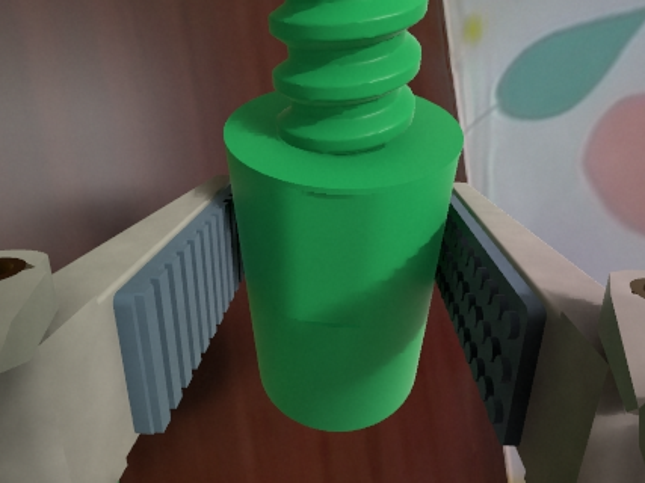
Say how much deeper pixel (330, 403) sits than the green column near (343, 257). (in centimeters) by 2.6 centimeters
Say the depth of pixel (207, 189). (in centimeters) Looks like 8.8 centimeters.
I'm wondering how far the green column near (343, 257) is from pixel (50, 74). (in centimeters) Roughly 15.0 centimeters in a straight line.
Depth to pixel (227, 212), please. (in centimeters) About 8.3 centimeters from the camera.
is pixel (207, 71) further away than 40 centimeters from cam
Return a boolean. false
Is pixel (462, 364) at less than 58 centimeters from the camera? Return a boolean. true
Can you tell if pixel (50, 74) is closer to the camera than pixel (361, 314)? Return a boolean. false
